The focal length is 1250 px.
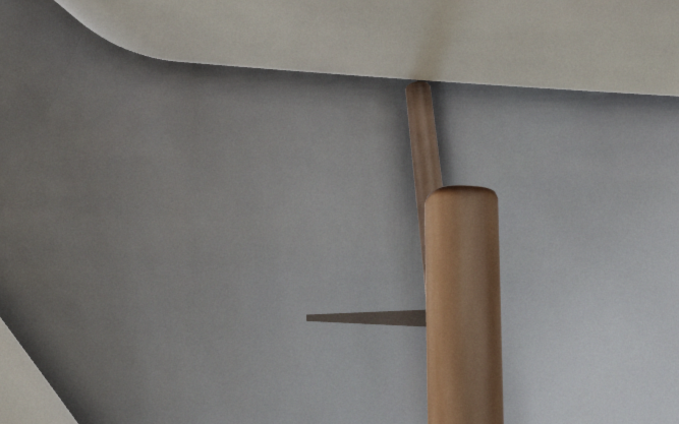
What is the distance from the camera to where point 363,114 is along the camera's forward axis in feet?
0.925

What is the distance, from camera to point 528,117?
0.274 m

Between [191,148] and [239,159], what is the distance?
0.038 ft

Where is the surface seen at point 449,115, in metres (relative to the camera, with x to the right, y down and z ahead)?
(0.024, -0.022, 0.278)

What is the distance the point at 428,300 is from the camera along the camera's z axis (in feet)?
0.417

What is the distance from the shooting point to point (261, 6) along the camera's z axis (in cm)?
23.6

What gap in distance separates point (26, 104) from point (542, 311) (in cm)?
13.0

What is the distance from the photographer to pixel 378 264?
27.2cm

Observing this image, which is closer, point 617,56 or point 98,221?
point 617,56

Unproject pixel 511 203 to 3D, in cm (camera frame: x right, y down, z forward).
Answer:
(3.7, -0.2, 26.9)

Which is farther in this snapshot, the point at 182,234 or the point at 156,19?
the point at 182,234

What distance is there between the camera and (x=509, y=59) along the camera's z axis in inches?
9.68

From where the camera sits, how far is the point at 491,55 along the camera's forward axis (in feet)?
0.804

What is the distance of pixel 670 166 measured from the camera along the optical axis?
0.264m

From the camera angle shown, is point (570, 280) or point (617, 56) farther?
point (570, 280)

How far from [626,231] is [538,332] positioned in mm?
29

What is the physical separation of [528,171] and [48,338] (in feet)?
0.371
